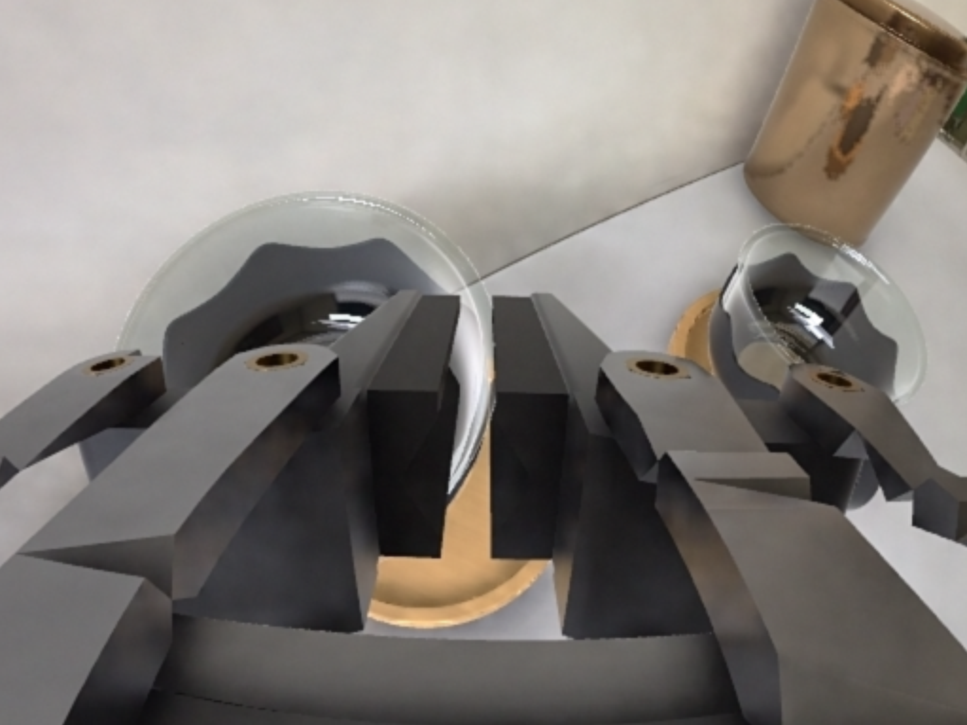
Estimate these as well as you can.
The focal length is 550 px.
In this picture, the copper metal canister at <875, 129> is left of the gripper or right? Right
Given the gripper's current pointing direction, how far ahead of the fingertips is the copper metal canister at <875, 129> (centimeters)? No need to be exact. 12 centimeters
